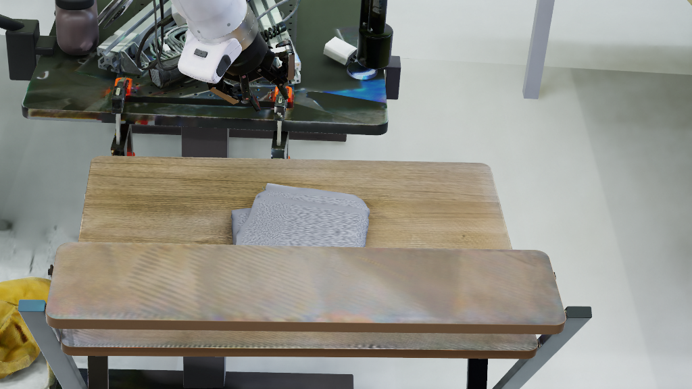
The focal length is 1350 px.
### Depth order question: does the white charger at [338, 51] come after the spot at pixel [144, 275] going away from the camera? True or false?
True

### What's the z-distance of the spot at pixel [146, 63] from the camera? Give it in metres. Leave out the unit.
2.30

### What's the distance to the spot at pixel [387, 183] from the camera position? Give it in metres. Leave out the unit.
2.08

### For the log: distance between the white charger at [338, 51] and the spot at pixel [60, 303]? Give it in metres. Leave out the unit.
0.90

